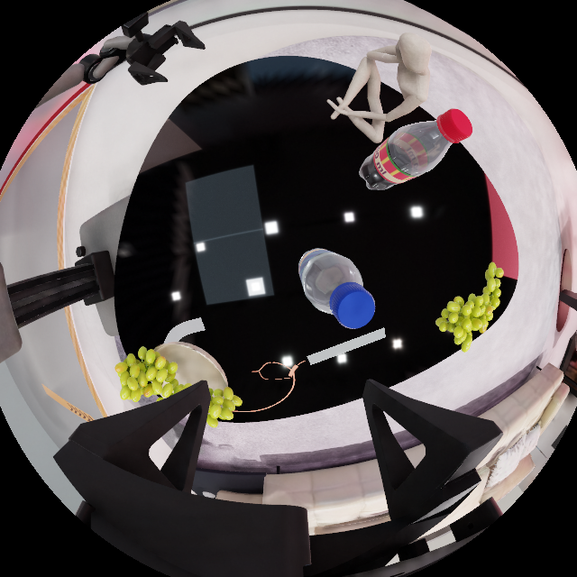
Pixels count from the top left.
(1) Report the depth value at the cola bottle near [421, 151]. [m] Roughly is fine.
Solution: Around 0.16 meters.
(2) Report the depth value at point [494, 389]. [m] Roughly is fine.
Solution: Around 0.95 meters.
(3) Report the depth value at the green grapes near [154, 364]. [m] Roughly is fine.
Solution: Around 0.35 meters.
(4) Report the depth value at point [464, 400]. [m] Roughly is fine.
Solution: Around 0.95 meters.
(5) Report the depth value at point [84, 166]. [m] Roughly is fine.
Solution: Around 0.62 meters.
